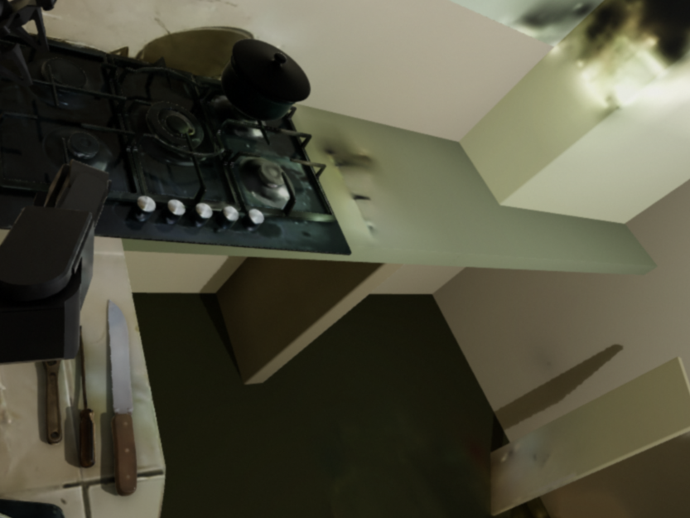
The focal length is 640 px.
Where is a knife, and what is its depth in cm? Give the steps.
Location: (118, 425)
Edge pixels: (114, 303), (127, 495)
Size in pixels = √((127 − 114)² + (495 − 303)²) = 192 px
True size ≈ 32.3 cm
Depth = focal length × true size ÷ size in pixels = 640 × 32.3 ÷ 192 = 107.7 cm
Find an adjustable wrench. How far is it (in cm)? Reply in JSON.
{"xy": [53, 383], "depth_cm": 99.0}
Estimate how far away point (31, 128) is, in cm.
125.3
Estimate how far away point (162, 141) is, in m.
1.35
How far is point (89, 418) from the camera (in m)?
0.97
